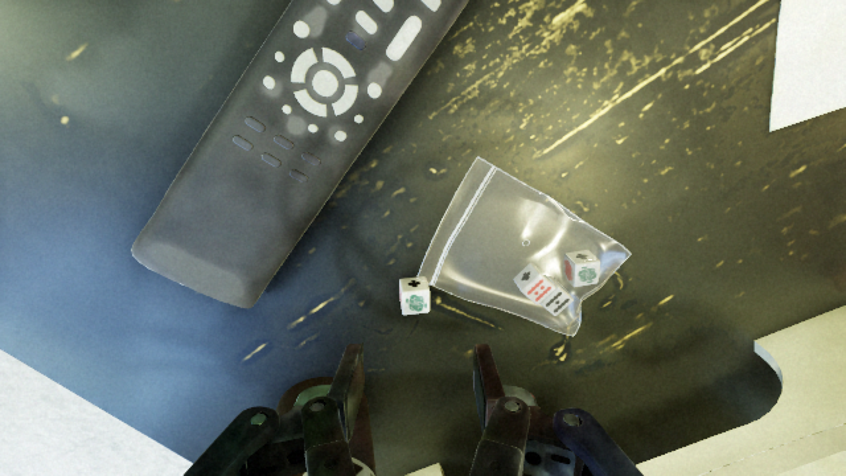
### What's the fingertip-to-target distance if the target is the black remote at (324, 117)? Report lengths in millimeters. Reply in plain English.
The gap is 113 mm.

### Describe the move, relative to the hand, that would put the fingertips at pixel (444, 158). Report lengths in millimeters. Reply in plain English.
Approximately 13 mm right, 82 mm up and 60 mm forward.

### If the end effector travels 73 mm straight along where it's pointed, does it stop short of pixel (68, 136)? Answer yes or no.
no

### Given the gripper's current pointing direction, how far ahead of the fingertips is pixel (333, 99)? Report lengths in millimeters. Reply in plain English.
Still 20 mm.

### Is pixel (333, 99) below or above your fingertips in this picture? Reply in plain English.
In the picture, pixel (333, 99) is above the fingertips.

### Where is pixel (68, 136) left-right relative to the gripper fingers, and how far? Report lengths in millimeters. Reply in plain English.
Roughly 161 mm left.

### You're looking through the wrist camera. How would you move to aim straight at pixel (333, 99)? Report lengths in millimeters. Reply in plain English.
Roughly 35 mm left and 111 mm up.

